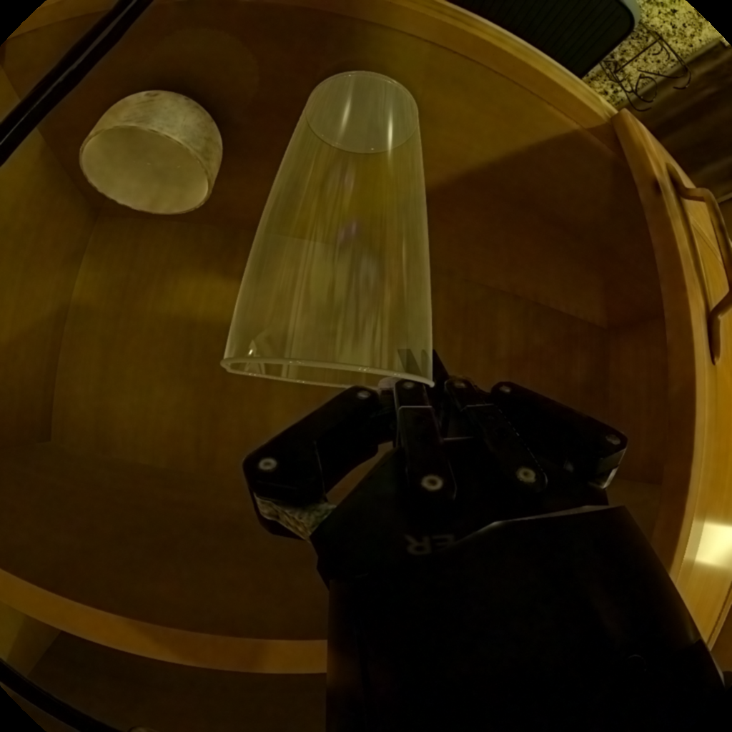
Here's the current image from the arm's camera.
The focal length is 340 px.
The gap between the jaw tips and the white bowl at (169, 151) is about 26.0cm.
